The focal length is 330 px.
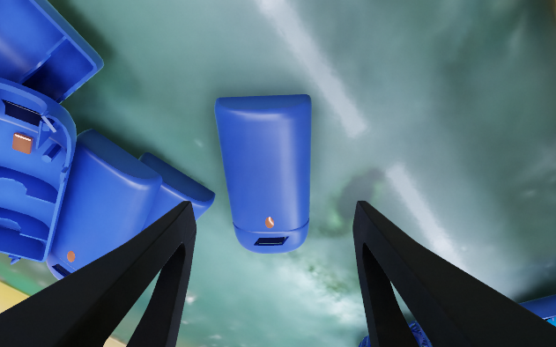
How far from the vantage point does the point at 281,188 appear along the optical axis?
15.5 cm

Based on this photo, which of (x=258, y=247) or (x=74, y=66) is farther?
(x=258, y=247)

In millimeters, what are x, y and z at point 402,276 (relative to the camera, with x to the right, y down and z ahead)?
(28, 24, 75)

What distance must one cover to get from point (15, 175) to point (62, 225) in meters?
0.030

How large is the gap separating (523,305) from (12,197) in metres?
0.311

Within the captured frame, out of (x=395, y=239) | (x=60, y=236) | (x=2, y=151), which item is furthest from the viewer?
(x=60, y=236)

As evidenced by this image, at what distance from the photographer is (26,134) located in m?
0.136

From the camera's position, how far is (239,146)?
142 mm

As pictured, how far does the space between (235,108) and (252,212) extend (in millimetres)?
55

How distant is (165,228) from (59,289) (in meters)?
0.031

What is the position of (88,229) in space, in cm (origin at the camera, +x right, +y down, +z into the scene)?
(-8.9, 2.6, 15.5)

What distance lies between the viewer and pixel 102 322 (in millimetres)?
62

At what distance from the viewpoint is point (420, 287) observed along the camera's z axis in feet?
0.217

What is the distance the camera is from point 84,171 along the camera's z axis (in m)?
0.143

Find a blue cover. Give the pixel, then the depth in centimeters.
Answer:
(270, 213), 16.4 centimeters

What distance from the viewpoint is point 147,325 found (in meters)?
0.096

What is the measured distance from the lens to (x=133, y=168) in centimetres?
14.5

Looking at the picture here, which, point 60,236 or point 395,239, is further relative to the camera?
point 60,236
